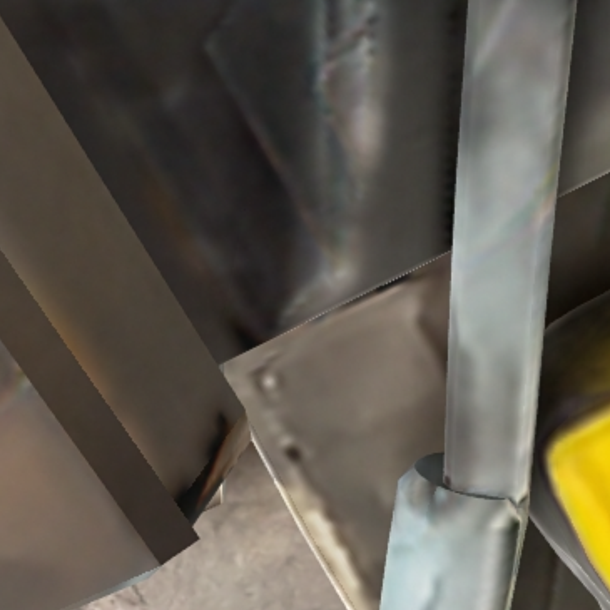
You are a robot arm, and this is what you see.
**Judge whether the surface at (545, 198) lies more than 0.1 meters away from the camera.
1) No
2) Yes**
2

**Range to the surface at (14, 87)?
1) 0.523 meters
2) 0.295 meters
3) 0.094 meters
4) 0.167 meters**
4

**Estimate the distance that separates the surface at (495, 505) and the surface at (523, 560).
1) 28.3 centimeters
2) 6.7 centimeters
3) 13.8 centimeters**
2

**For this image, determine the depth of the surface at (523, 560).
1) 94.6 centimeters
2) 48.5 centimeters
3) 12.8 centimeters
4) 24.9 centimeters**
4

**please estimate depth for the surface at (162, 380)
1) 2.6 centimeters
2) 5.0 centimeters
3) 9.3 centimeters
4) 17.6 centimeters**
4

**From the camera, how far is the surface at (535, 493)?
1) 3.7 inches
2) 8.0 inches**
2

